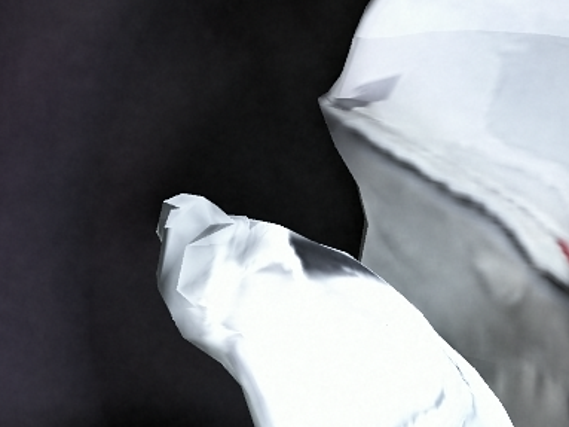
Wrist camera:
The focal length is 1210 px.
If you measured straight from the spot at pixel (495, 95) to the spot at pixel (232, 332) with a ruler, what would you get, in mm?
51 mm
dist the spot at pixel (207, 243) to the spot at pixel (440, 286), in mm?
62 mm
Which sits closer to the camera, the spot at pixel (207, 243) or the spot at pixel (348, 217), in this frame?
the spot at pixel (207, 243)
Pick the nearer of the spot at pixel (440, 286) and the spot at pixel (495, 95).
the spot at pixel (495, 95)
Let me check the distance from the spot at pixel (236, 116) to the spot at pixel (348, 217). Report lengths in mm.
22 mm
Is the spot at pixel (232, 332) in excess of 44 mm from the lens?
yes
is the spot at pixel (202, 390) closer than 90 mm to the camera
no
